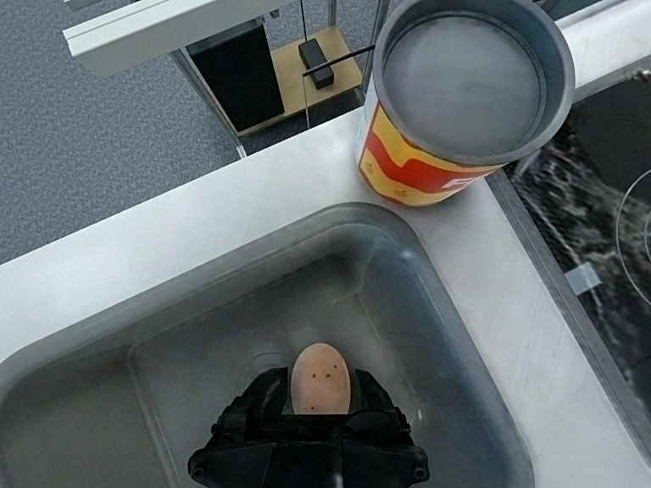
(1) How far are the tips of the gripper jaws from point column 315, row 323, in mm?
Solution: 42
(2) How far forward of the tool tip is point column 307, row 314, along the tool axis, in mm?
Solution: 18
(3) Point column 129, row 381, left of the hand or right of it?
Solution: left
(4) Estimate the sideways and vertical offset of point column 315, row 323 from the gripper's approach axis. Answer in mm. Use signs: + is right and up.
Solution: [-4, 37]
